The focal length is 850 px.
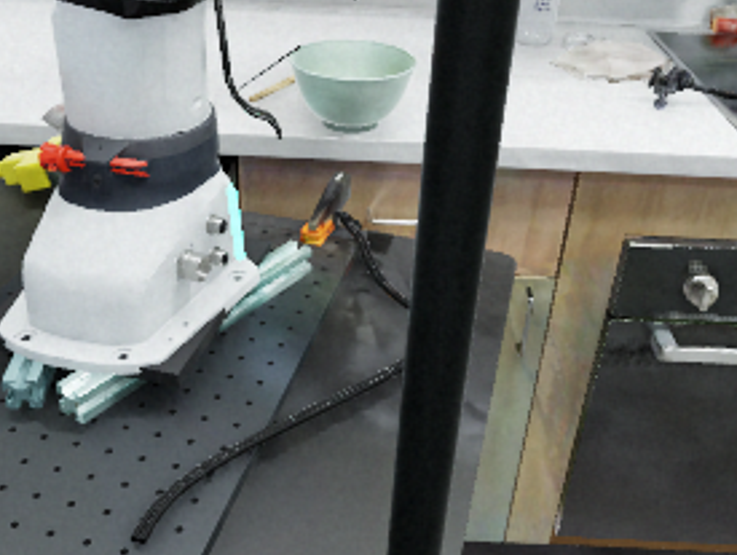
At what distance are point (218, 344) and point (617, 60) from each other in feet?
3.049

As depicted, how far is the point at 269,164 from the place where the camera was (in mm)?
1148

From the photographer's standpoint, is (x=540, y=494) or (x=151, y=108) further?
(x=540, y=494)

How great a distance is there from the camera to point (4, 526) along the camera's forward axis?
1.732 feet

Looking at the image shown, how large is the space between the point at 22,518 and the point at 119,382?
125 millimetres

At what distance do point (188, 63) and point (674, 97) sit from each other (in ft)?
2.972

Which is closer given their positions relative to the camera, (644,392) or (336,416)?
(336,416)

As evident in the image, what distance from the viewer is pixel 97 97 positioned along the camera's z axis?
606 mm

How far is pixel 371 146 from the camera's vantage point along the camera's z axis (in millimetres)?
1111

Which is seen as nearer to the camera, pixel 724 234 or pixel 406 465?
pixel 406 465

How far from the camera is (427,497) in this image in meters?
0.363

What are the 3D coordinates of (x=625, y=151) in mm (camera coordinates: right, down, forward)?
(333, -163, 1113)

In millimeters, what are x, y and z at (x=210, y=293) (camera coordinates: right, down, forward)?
(-129, 13, 688)

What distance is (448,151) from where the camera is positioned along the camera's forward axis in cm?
28.2

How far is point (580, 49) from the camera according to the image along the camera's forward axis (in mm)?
1424

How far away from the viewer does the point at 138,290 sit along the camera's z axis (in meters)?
0.608

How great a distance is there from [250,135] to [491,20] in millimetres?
873
